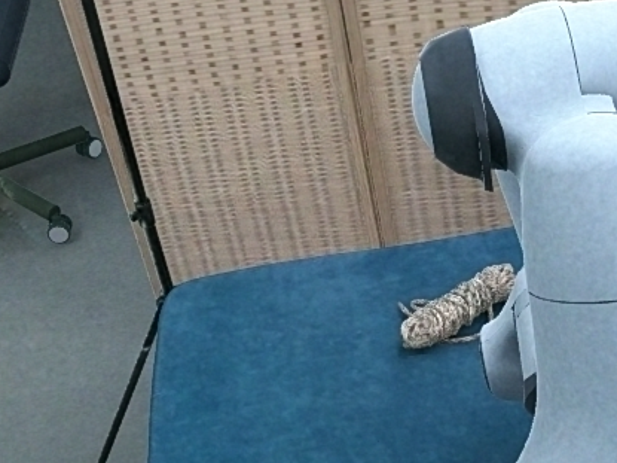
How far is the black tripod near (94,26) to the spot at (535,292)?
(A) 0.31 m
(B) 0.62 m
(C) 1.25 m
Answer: C
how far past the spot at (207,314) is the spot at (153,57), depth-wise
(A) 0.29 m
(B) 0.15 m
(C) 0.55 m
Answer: C
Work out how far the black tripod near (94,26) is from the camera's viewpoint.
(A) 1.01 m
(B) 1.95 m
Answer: B
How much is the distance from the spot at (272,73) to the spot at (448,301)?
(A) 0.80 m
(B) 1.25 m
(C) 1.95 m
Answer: A
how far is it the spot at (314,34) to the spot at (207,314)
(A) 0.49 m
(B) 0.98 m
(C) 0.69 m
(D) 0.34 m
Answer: C
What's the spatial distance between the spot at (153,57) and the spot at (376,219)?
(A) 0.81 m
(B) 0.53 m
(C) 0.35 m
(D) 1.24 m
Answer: B
